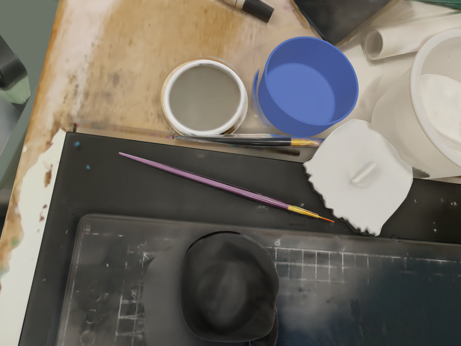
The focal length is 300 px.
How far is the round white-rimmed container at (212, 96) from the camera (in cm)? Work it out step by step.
True size ≈ 7.2 cm
Edge pixels: (160, 98), (247, 95)
Apparent size = √((247 - 160)² + (98 - 95)²) = 87 px
Distance from the camera = focal length × true size / apparent size = 300 × 7.2 / 87 = 24.8 cm
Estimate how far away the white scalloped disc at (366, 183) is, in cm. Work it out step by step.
True size ≈ 7.8 cm
Edge pixels: (323, 140), (394, 211)
Apparent size = √((394 - 323)² + (211 - 140)²) = 100 px
Distance from the camera = focal length × true size / apparent size = 300 × 7.8 / 100 = 23.4 cm
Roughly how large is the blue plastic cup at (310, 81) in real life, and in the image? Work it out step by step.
True size ≈ 8.2 cm
Edge pixels: (262, 110), (348, 59)
Apparent size = √((348 - 262)² + (110 - 59)²) = 100 px
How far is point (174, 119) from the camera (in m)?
0.246
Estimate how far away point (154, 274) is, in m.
0.200
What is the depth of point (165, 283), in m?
0.200
